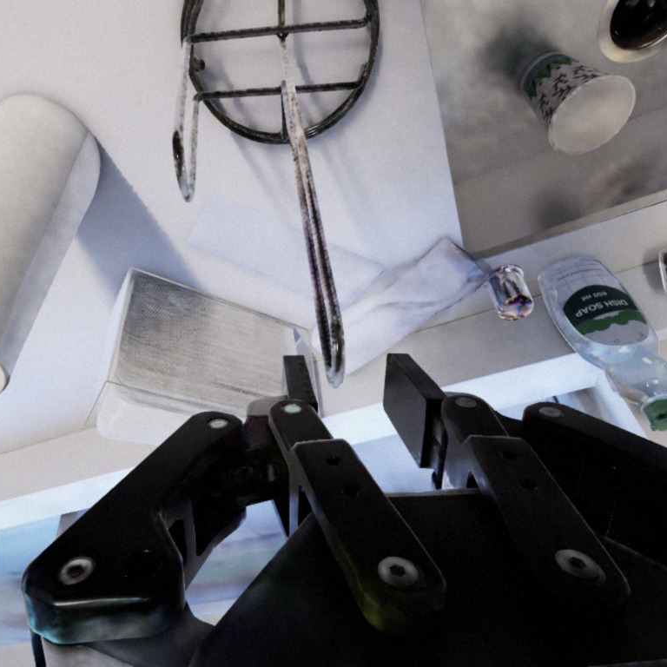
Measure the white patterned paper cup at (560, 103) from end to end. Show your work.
True span ~ 12.8 cm
Edges: (520, 88), (623, 126)
Apparent span = sqrt((623 - 520)**2 + (126 - 88)**2) = 110 px
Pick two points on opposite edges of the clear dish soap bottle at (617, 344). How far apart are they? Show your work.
True span ~ 7.7 cm
Edges: (591, 363), (649, 322)
Apparent span = sqrt((649 - 591)**2 + (363 - 322)**2) = 71 px
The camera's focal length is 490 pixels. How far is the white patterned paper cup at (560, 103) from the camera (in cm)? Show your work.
Distance from the camera = focal length * true span / apparent span = 490 * 12.8 / 110 = 57.0 cm
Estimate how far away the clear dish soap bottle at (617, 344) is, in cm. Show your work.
Distance from the camera = focal length * true span / apparent span = 490 * 7.7 / 71 = 53.1 cm
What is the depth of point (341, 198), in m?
0.536
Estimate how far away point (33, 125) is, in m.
0.409
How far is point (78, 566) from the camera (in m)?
0.074
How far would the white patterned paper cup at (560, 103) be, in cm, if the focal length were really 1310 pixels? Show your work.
Distance from the camera = focal length * true span / apparent span = 1310 * 12.8 / 110 = 152.4 cm
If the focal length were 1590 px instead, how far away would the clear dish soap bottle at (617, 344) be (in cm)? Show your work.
Distance from the camera = focal length * true span / apparent span = 1590 * 7.7 / 71 = 172.4 cm
